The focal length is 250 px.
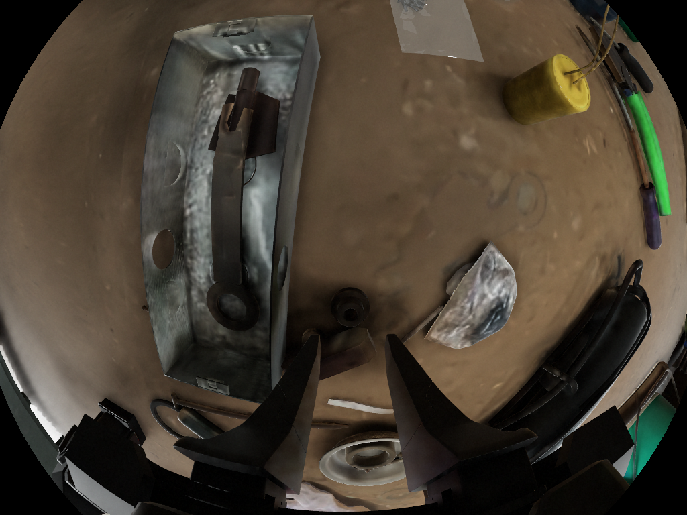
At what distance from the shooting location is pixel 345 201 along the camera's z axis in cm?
14.6

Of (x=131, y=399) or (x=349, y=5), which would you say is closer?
(x=349, y=5)

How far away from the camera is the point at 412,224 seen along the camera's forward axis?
150mm

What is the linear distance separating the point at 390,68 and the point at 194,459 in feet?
0.679

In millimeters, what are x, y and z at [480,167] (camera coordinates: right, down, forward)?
(89, -58, 140)

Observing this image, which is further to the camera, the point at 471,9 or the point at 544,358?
the point at 544,358

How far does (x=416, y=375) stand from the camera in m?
0.087

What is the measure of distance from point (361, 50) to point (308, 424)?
0.203 metres

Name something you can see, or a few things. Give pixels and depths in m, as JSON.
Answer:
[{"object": "dark flanged bushing", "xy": [348, 294], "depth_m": 0.154}, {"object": "black angle grinder", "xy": [595, 363], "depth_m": 0.129}, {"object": "yellow capacitor", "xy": [551, 98], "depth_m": 0.086}]

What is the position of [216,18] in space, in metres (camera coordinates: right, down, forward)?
(-0.094, -0.176, 0.109)

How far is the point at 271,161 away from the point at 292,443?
14.0 cm

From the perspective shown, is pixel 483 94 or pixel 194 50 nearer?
pixel 194 50

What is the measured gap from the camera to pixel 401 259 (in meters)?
0.155

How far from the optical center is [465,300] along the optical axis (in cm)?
15.4

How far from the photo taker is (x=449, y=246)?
0.503 ft

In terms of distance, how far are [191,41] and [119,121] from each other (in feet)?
0.330

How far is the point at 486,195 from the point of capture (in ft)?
0.474

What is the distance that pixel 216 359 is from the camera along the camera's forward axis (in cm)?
16.0
